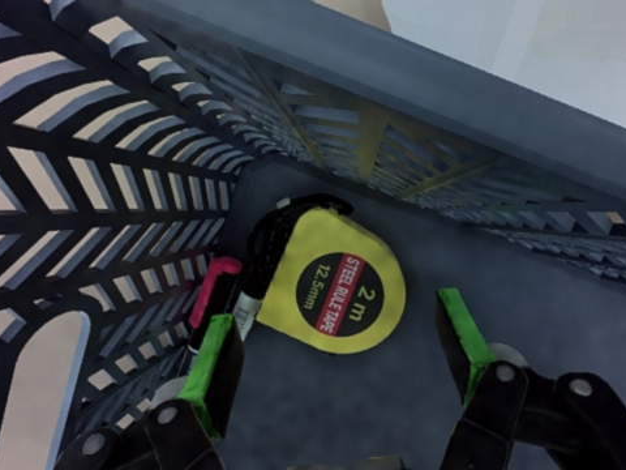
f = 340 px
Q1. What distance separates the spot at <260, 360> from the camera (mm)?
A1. Close to 178 mm.

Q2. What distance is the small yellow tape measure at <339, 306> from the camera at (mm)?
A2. 145 mm or so.

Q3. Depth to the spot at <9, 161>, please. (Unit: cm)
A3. The depth is 6.7 cm.

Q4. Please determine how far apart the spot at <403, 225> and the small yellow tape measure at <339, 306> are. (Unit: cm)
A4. I get 4.9 cm.

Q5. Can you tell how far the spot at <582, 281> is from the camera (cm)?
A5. Somewhere near 14.7 cm.

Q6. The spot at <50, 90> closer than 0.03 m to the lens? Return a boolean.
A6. false

